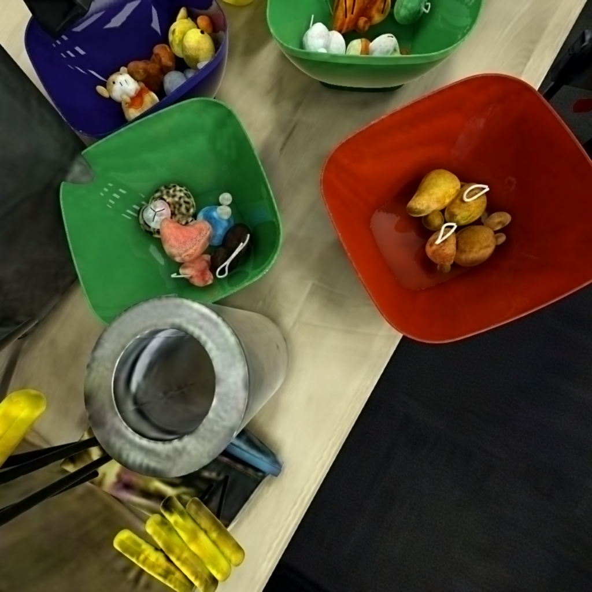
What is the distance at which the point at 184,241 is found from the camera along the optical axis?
0.924 feet

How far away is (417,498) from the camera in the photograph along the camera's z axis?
105.7 cm

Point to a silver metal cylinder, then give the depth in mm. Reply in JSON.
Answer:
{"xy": [177, 357], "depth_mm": 234}

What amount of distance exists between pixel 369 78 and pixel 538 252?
0.235m

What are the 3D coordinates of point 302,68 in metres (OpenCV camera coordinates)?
(0.006, -0.237, 0.288)

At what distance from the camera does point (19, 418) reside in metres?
0.140

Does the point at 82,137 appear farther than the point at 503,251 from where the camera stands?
Yes

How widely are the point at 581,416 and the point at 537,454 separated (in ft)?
0.696

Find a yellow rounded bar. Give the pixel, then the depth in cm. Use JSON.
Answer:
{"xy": [157, 566], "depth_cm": 18.1}

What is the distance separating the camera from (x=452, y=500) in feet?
3.418

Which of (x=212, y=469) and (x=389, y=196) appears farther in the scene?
(x=389, y=196)

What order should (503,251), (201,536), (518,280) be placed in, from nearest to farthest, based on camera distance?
1. (201,536)
2. (518,280)
3. (503,251)

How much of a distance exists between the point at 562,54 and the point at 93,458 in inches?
78.98

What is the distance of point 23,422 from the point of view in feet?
0.465

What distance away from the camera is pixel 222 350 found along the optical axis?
16.0cm

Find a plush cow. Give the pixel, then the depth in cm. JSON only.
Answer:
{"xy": [139, 97], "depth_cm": 32.4}

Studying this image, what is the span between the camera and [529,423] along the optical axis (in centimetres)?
104.0

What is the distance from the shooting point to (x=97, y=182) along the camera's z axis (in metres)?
0.297

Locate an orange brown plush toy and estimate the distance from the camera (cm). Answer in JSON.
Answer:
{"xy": [477, 239], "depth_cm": 25.9}

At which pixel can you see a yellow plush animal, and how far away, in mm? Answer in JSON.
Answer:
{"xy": [186, 33], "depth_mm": 307}

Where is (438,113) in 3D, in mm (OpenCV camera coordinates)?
(131, -168, 255)

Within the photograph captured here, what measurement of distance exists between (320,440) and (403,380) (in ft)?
3.063
